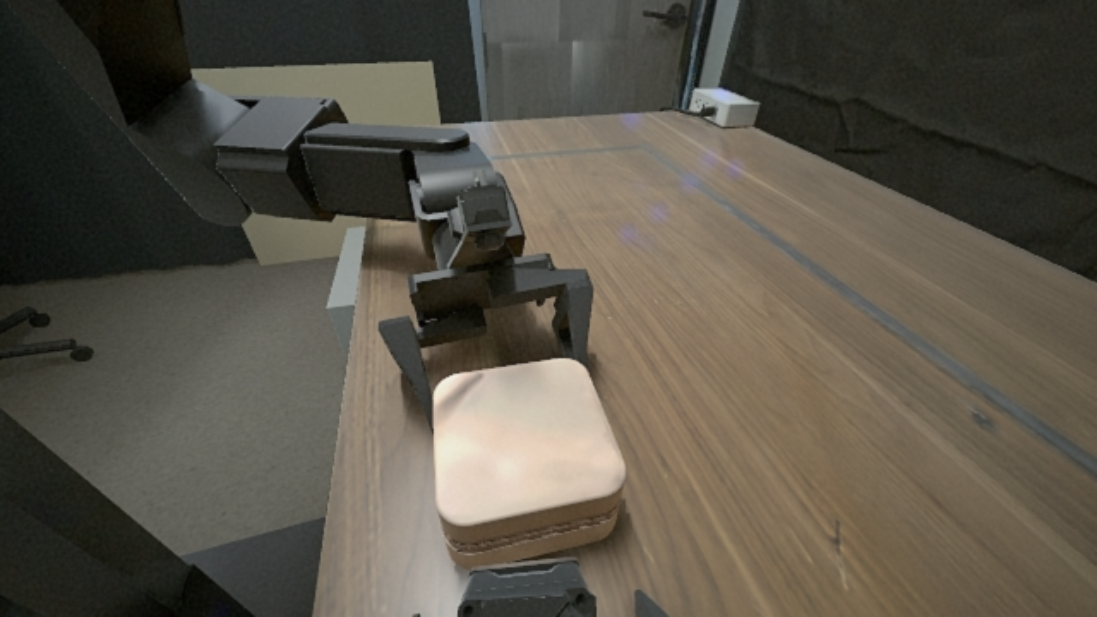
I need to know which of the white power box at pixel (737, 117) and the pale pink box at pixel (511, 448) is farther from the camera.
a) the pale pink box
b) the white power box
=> b
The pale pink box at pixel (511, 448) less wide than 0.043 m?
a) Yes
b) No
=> b
